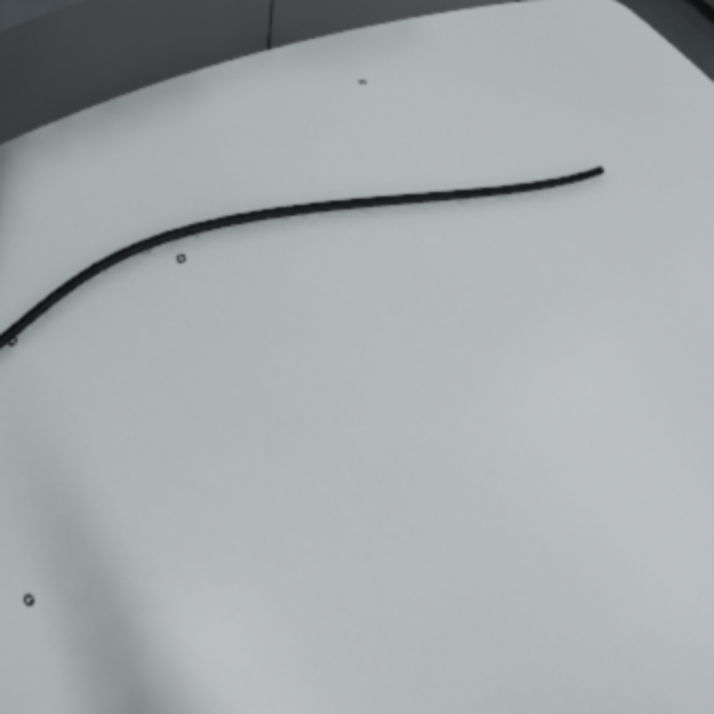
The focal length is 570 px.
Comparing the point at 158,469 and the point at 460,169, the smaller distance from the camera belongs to the point at 158,469.
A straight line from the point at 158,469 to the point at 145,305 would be 75 mm long.
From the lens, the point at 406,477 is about 232 mm away.
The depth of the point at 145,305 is 250 mm.
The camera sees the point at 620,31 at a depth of 415 mm.
